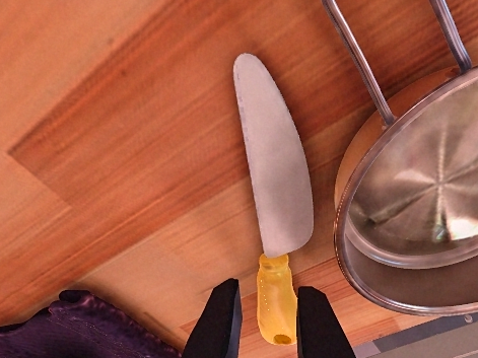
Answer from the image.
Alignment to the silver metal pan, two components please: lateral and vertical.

Right: 0.067 m; up: 0.058 m

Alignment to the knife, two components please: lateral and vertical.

Right: 0.004 m; up: 0.053 m

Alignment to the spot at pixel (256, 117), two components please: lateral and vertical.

Left: 0.004 m; up: 0.078 m

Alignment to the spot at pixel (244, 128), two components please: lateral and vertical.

Left: 0.009 m; up: 0.074 m

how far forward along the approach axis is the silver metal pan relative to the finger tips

Approximately 0.017 m

